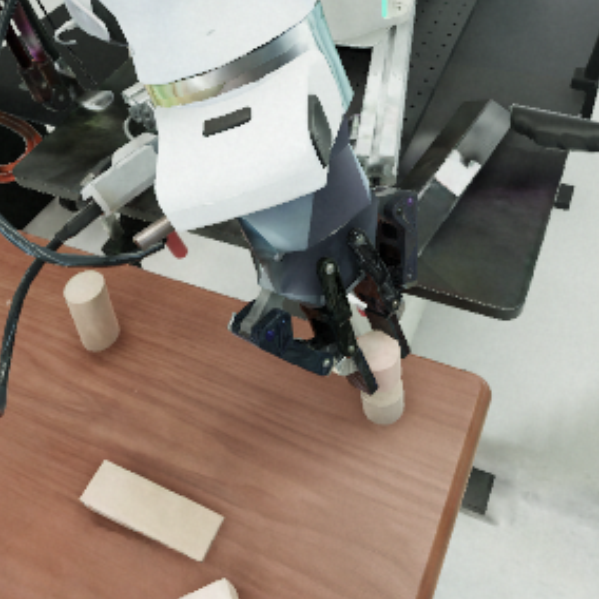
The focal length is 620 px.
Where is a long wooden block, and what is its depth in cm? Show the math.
Pixel: (127, 492)
Edge pixels: (90, 481), (213, 539)
Size in pixels = sqrt((213 - 90)**2 + (539 - 481)**2) = 136 px
Physical size ~ 9.1 cm
Depth = focal length * physical size / size in pixels = 620 * 9.1 / 136 = 41.5 cm
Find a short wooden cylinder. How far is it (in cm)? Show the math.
Pixel: (389, 374)
Edge pixels: (373, 331), (394, 385)
Size in pixels = sqrt((394 - 373)**2 + (385 - 331)**2) = 58 px
Physical size ~ 3.7 cm
Depth = focal length * physical size / size in pixels = 620 * 3.7 / 58 = 39.6 cm
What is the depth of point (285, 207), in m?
0.295
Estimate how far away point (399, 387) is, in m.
0.418
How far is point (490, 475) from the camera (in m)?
1.095
